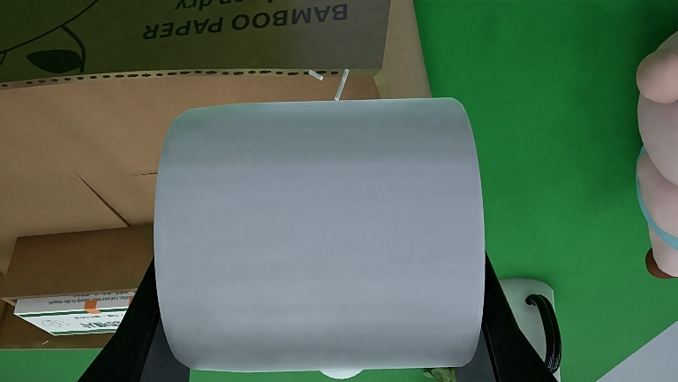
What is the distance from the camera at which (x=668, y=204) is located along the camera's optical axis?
0.364 m

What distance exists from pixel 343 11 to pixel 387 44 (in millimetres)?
25

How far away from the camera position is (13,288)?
53.9 centimetres

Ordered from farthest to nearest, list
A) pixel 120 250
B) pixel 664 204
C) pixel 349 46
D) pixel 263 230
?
pixel 120 250 → pixel 664 204 → pixel 349 46 → pixel 263 230

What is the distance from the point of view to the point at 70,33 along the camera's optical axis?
0.306 metres

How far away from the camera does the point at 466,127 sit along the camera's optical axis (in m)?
0.117

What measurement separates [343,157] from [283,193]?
0.039 ft

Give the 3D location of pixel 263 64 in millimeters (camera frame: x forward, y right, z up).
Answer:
(275, -31, 52)

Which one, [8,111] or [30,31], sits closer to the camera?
[30,31]

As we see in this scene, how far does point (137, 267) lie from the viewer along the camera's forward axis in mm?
522

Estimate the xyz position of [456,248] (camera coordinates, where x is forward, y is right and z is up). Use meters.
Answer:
(0.109, 0.019, -0.009)

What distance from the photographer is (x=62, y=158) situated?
1.514 feet

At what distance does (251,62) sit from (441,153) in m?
0.179

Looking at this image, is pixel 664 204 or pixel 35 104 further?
pixel 35 104

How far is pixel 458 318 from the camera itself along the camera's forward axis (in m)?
0.112

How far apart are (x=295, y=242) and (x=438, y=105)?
1.51 inches

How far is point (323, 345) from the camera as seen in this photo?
11.6 cm
